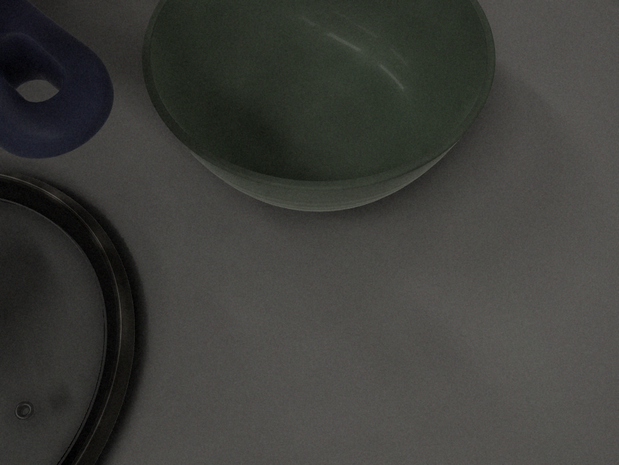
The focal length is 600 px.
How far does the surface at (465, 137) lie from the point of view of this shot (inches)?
11.0 inches.

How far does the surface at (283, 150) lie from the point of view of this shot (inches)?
10.6 inches.

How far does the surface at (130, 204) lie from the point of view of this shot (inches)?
10.4 inches.

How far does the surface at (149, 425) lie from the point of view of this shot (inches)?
8.7 inches.

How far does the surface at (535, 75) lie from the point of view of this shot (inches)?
11.7 inches.

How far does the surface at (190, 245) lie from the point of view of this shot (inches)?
10.0 inches.

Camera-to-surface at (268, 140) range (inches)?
10.7 inches.

